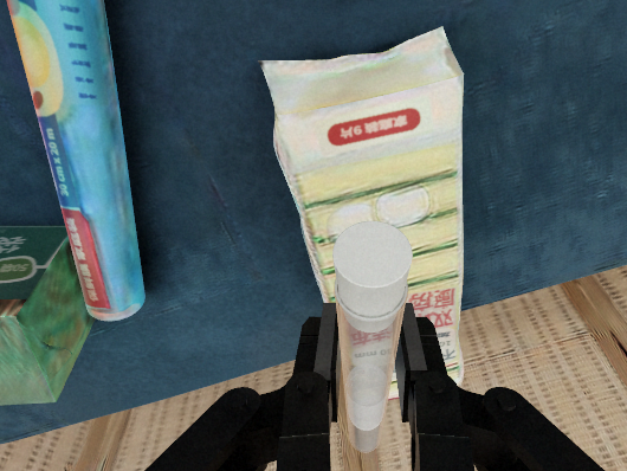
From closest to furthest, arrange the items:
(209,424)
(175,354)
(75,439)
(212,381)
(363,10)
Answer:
(209,424) < (363,10) < (175,354) < (212,381) < (75,439)

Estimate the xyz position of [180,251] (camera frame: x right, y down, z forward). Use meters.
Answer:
(-0.113, 0.013, 0.395)

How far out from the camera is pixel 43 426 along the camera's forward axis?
0.555 metres

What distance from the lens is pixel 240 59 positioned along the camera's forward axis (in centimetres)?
29.3

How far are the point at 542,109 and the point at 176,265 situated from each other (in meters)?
0.331

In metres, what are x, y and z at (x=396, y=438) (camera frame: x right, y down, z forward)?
(0.149, 0.356, 0.767)

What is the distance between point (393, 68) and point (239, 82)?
11.0 cm

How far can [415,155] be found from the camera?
0.260 m

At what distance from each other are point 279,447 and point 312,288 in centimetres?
32.4

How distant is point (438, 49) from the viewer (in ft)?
0.817

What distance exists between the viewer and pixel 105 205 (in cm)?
31.4

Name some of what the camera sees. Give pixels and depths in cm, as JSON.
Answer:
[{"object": "clear tube", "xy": [368, 387], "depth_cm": 16.2}]

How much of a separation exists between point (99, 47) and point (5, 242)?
0.184 metres

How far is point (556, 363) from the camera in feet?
2.468

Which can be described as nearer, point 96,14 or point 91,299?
point 96,14

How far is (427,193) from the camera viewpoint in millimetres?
278

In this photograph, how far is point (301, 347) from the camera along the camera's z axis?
0.148m

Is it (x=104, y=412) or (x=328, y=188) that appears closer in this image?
(x=328, y=188)
